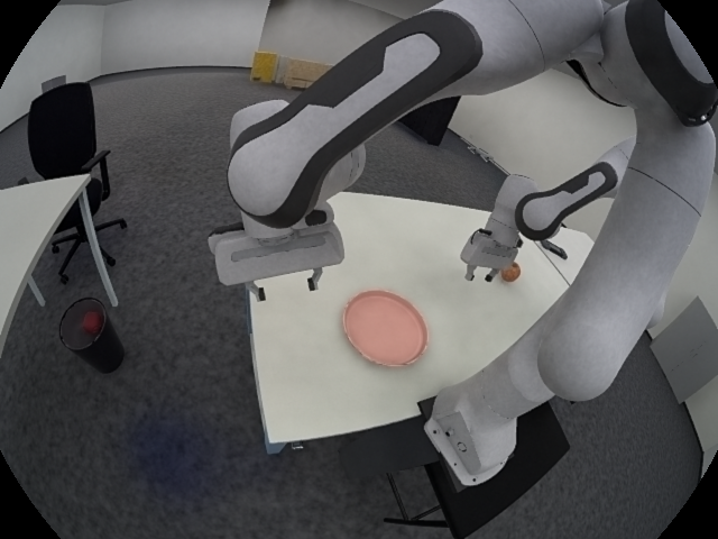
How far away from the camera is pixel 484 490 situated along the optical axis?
0.53 m

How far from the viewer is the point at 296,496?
0.83 metres

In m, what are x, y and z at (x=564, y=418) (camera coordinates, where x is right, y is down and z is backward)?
(1.480, 1.069, -1.398)

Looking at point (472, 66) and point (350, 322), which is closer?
point (472, 66)

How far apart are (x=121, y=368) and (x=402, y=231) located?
4.608 feet

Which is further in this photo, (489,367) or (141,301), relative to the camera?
(141,301)

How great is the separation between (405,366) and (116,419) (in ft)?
4.14

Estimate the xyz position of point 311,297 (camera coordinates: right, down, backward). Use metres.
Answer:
(-0.107, 0.062, -0.613)

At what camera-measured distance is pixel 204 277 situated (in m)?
1.44

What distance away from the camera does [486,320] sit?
2.379 ft

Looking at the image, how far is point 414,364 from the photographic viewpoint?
0.56m

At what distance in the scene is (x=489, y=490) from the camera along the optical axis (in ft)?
1.73

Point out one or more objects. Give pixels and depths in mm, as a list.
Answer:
- pink plate [374,336]: 581 mm
- chair [95,199]: 1046 mm
- waste bin [86,338]: 782 mm

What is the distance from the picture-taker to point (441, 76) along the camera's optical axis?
15.2 cm

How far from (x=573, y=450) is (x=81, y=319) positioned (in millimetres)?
2972

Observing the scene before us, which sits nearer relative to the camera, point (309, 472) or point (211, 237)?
point (211, 237)

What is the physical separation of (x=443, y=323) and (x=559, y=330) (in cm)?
45.8

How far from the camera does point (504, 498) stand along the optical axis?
20.11 inches
